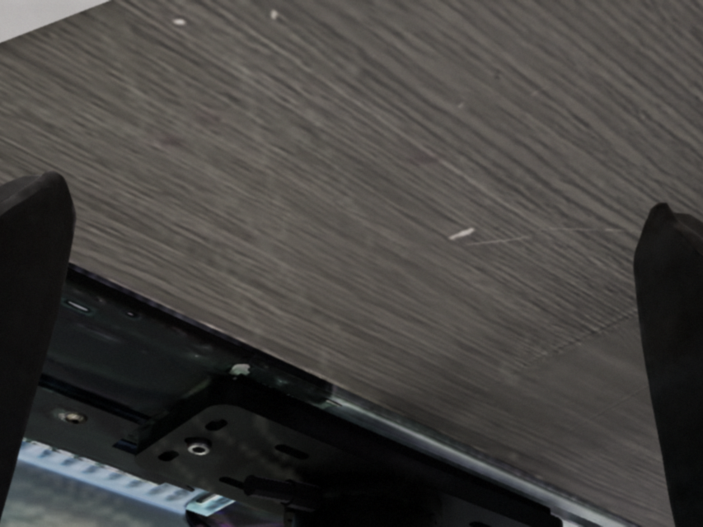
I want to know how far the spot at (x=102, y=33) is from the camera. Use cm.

about 24.8 centimetres

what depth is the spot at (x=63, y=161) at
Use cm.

about 28.5 centimetres

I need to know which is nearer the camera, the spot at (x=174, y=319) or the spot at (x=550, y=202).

the spot at (x=550, y=202)

